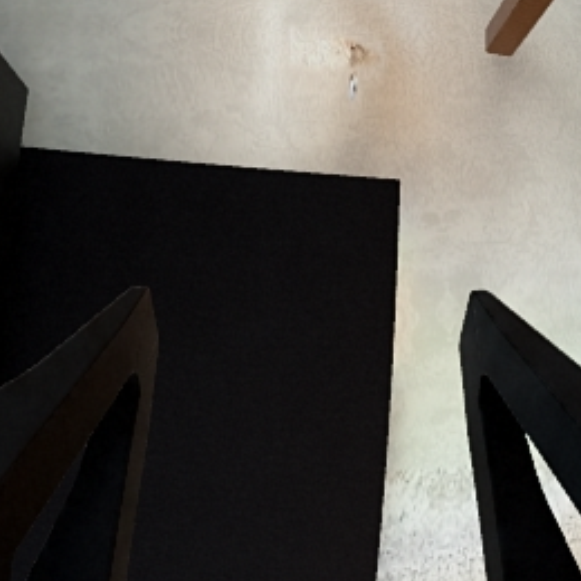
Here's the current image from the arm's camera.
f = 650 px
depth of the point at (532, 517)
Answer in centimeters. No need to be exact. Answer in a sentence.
From the lens, the point at (532, 517) is about 9 centimeters away.
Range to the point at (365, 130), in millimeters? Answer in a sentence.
The distance from the camera to the point at (365, 130) is 937 millimeters.
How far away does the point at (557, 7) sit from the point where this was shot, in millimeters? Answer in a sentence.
The distance between the lens and the point at (557, 7) is 971 millimeters.
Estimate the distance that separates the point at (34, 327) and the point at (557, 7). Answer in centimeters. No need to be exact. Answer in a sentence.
The point at (557, 7) lies at a distance from the point at (34, 327) of about 99 centimeters.
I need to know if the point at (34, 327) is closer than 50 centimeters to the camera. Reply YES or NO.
NO
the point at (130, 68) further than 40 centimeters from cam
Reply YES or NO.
YES
